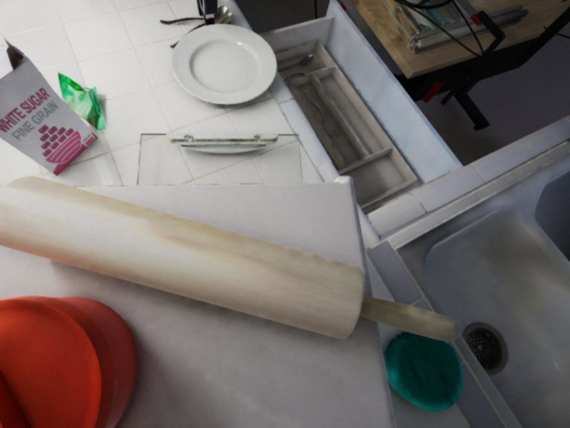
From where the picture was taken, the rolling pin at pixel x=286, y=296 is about 0.193 meters away.
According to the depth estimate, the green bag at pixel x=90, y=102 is 0.496 meters from the camera.
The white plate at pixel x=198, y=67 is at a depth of 0.566 meters.
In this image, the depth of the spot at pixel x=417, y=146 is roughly 0.726 meters.
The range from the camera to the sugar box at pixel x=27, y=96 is 0.363 meters.
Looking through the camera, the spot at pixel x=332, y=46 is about 0.869 meters away.
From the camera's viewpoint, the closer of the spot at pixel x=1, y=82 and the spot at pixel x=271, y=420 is the spot at pixel x=271, y=420.
